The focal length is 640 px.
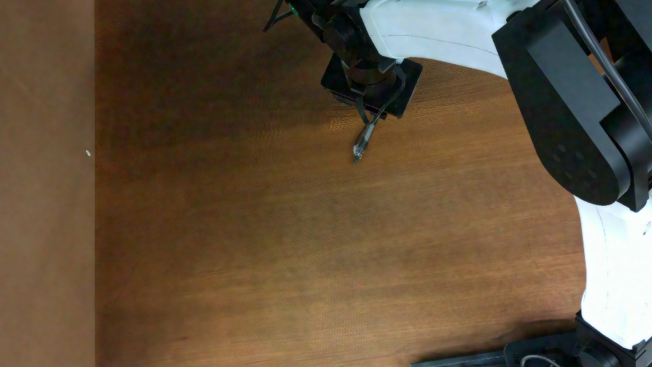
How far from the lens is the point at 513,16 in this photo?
1.242 feet

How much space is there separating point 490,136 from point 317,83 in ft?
0.777

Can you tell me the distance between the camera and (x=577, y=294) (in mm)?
735

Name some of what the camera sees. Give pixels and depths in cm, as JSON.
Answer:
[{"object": "pen", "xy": [370, 129], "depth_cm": 81.7}]

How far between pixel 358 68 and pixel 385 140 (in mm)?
216

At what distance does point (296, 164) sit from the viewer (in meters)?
0.815

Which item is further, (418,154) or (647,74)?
(418,154)

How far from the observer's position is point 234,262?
30.34 inches

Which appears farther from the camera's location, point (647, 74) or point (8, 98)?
point (8, 98)

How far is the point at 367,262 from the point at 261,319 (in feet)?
0.464

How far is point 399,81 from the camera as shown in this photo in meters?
0.719

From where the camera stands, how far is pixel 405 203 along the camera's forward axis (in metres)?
0.788

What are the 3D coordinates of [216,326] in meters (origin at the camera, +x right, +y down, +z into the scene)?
(-0.127, 0.166, 0.742)

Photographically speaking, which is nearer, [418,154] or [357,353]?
[357,353]

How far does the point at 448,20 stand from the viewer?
1.447 feet

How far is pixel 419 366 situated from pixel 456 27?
399 millimetres

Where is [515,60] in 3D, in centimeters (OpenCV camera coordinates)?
(10.9, -7.1, 36.8)

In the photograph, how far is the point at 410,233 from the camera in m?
0.773
